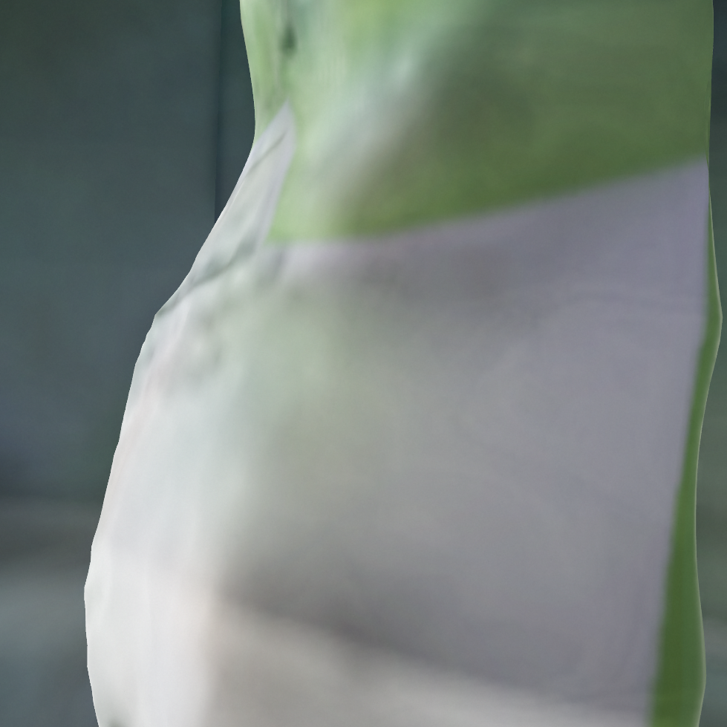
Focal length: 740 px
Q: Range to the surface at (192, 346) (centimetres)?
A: 8.9 cm.
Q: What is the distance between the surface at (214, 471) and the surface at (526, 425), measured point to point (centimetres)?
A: 3.5 cm.
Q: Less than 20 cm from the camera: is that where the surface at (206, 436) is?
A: Yes.
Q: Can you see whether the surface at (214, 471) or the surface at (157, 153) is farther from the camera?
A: The surface at (157, 153).
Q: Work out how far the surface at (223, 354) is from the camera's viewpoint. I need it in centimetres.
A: 8.0 cm.
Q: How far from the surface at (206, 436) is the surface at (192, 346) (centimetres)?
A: 1.4 cm.
